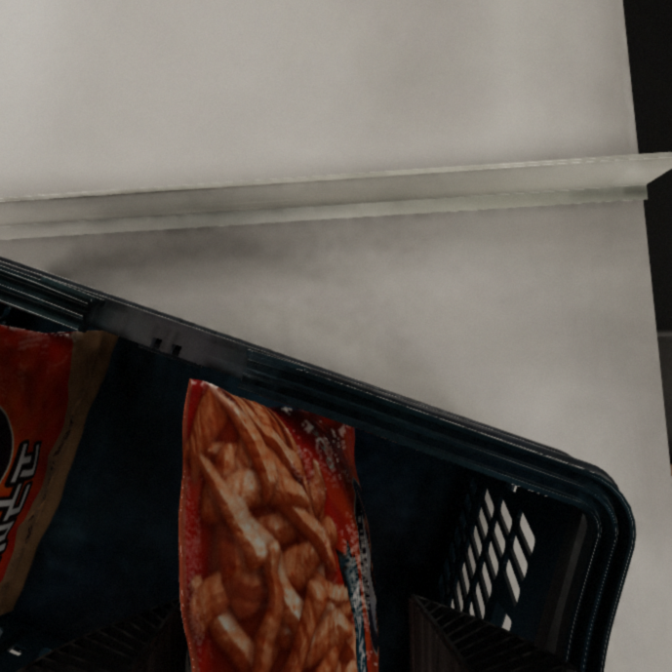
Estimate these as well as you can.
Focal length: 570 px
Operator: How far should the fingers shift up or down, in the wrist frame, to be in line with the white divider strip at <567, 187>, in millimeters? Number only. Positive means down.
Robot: -189
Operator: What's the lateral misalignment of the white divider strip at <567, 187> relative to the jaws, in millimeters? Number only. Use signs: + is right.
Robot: +160
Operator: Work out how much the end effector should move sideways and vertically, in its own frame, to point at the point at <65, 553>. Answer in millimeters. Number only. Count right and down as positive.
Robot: (-135, +24)
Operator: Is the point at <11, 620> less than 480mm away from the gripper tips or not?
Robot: yes
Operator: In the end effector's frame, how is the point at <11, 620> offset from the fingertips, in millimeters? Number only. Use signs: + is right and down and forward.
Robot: (-164, +60, +152)
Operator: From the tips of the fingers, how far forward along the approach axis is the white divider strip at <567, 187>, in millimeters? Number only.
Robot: 134
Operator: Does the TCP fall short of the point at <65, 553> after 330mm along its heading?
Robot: no
